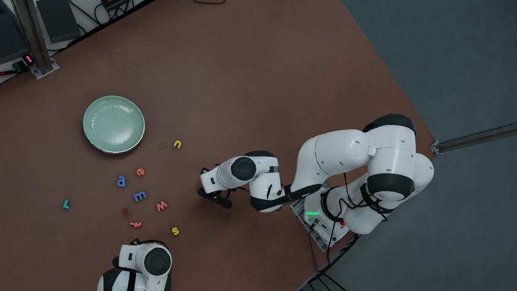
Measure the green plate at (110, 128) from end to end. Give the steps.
Real span ≈ 19.9 cm
Edges: (82, 124), (144, 124)
Span in the image = 144 − 82 = 62 px
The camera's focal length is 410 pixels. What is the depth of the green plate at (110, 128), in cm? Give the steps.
Distance = focal length × real span / span in the image = 410 × 19.9 / 62 = 131.6 cm
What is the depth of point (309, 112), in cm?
167.8
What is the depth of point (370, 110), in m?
1.774
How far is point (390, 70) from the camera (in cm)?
278.1
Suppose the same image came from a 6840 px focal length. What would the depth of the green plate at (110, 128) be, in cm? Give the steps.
Distance = focal length × real span / span in the image = 6840 × 19.9 / 62 = 2195.4 cm
